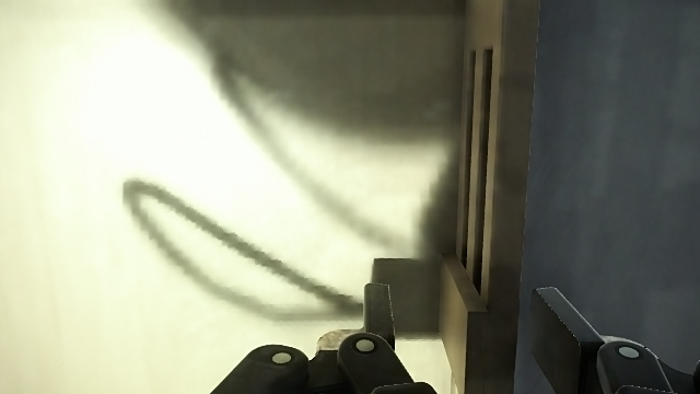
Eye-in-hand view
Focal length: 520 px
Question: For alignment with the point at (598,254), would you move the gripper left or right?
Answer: Right

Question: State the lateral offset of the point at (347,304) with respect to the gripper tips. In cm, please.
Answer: 3.5 cm left

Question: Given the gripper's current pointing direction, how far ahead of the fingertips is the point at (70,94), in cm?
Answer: 2.6 cm

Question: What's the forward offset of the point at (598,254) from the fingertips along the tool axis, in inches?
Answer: 1.1 in

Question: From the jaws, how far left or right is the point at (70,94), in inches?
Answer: 5.1 in left

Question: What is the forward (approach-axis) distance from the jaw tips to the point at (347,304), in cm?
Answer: 2.4 cm

